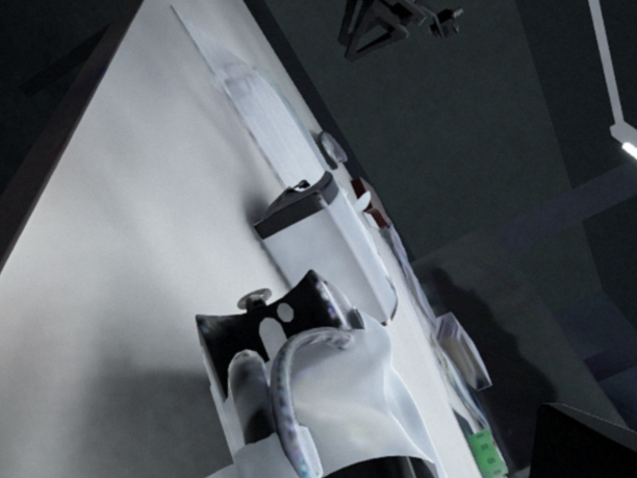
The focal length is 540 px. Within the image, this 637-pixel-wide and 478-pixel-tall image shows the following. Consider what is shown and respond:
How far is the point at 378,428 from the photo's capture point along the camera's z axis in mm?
254

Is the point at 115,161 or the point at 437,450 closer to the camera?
the point at 115,161

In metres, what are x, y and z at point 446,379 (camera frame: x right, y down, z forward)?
(0.418, 0.461, 1.778)

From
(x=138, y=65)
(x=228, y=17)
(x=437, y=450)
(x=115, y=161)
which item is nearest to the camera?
(x=115, y=161)

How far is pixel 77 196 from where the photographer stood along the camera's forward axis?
1.194 ft

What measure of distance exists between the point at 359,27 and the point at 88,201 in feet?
1.357

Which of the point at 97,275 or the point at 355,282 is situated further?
the point at 355,282

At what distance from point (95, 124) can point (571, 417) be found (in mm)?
440

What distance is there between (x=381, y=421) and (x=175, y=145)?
1.339ft

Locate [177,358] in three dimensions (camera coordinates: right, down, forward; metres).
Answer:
(-0.098, 0.083, 0.379)

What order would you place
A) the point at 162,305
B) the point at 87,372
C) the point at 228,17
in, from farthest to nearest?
the point at 228,17 → the point at 162,305 → the point at 87,372

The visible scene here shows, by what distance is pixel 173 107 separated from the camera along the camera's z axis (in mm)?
625

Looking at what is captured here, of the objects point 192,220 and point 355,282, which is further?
point 355,282

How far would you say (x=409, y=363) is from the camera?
4.154 feet

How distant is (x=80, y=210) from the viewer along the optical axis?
0.359m

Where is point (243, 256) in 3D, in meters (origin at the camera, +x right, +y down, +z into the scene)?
(-0.083, 0.019, 0.597)

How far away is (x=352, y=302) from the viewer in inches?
26.63

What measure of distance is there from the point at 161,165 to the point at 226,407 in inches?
11.70

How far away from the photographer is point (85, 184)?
0.380 m

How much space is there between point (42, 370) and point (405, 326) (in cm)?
131.2

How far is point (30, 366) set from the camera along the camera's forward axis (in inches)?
10.25

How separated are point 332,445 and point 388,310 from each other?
44.3 centimetres

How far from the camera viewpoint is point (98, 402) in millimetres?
289
